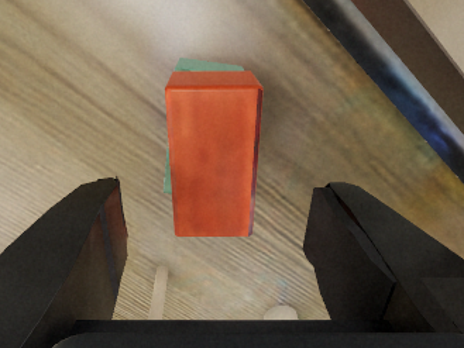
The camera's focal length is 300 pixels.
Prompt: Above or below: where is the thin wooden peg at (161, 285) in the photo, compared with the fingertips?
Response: Below.

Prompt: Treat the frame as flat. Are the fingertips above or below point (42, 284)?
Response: Above.

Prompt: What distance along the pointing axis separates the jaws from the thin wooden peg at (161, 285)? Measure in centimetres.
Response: 8.8 cm.

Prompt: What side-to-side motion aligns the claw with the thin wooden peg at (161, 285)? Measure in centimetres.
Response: 3.6 cm left.

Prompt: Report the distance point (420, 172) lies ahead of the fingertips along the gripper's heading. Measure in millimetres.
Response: 110 mm.

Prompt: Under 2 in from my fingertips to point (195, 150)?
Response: Yes.

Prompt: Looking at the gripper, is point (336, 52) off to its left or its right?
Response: Right.

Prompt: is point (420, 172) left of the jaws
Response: No.

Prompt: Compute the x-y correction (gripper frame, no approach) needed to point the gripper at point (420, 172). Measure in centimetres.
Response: 14.5 cm right, 5.0 cm down.

